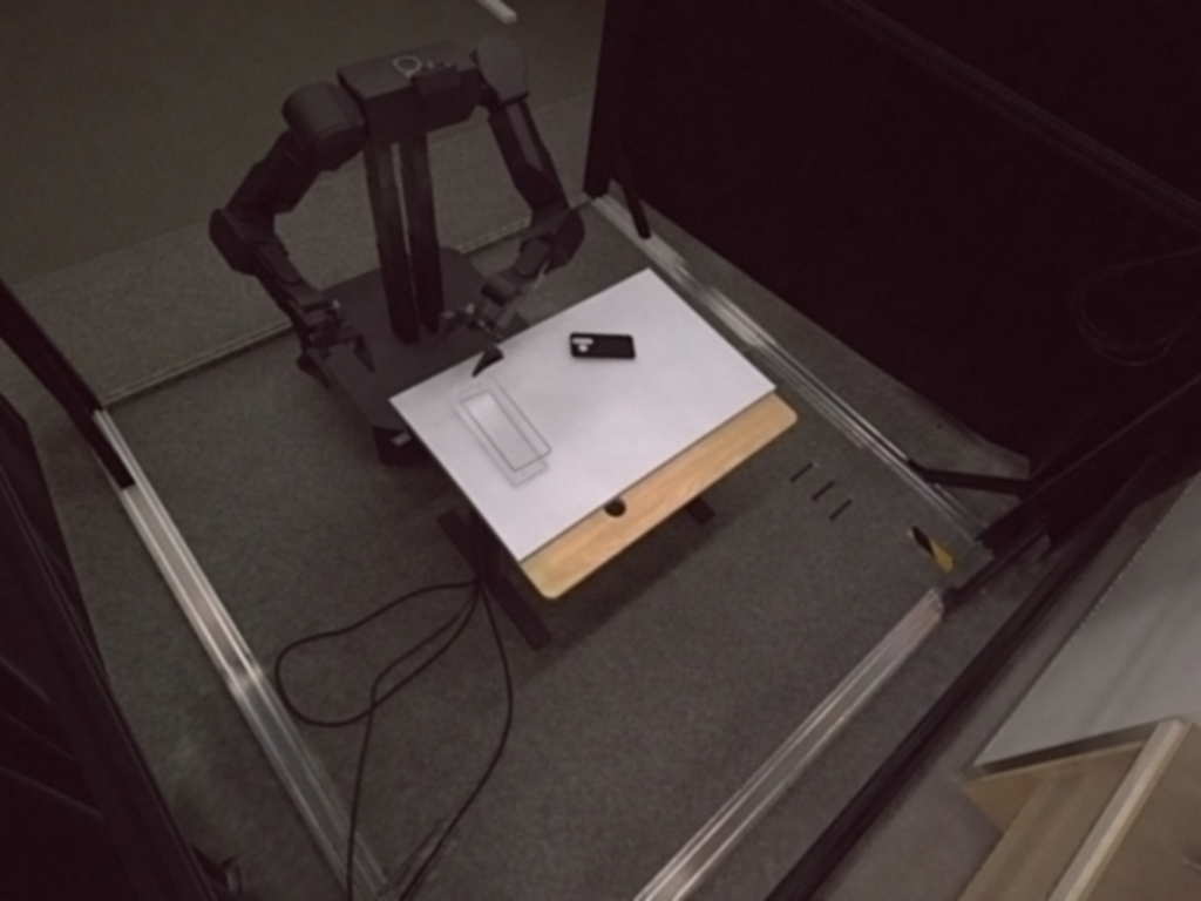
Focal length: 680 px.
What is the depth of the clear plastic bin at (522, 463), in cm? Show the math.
Actual size ≈ 26.8 cm
Edge pixels: (466, 381), (537, 474)
Size in pixels = √((537 - 466)² + (474 - 381)²) = 117 px
Distance from the camera = focal length × actual size / size in pixels = 680 × 26.8 / 117 = 155.8 cm
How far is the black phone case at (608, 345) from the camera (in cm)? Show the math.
Actual size ≈ 16.4 cm
Edge pixels: (570, 344), (634, 347)
Size in pixels = √((634 - 570)² + (347 - 344)²) = 64 px
Distance from the camera = focal length × actual size / size in pixels = 680 × 16.4 / 64 = 174.2 cm
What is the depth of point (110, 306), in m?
2.353
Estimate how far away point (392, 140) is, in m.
1.409
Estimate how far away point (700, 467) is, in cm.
159.4
